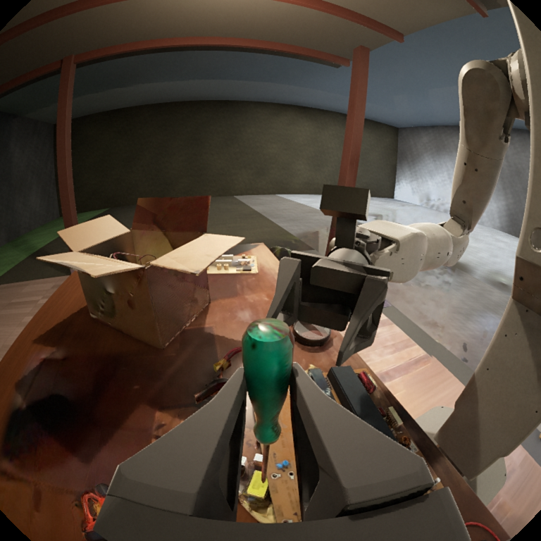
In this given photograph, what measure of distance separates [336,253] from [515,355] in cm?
37.0

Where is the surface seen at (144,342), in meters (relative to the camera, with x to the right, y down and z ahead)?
(-0.274, 0.158, 0.480)

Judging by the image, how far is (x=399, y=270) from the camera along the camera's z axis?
1.135 ft

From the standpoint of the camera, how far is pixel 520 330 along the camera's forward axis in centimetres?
24.8

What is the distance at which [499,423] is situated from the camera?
255 mm

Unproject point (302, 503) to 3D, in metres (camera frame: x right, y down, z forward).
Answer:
(0.012, 0.084, 0.061)

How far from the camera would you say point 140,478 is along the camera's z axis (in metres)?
0.032

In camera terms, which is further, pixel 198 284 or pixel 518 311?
pixel 198 284

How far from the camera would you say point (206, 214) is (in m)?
0.577

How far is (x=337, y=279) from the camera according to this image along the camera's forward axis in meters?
0.219

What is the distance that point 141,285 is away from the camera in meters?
0.410

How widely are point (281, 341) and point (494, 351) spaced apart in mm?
458

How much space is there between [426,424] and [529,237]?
796mm

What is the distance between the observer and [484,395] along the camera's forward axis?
0.301 meters

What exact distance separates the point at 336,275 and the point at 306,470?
0.169m

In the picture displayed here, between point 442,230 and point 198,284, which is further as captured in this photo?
point 198,284

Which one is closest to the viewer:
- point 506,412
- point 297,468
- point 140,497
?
point 140,497

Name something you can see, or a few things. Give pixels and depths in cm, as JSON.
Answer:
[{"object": "brown cardboard box", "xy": [165, 282], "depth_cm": 45.2}, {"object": "green screwdriver", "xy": [274, 349], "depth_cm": 8.6}]
